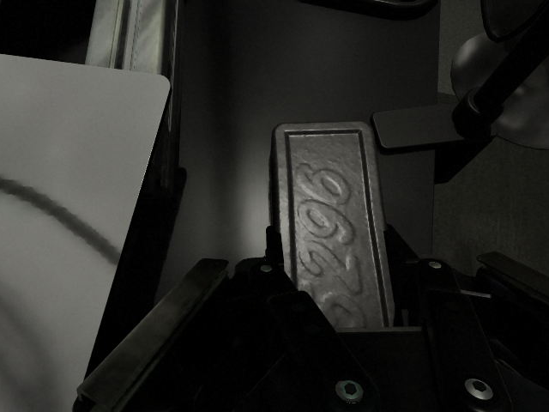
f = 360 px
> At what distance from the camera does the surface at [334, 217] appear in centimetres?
16 cm.
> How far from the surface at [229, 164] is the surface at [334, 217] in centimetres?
9 cm.
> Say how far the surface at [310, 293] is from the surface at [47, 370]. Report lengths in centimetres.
10 cm.
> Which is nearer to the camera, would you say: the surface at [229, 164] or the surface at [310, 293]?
The surface at [310, 293].
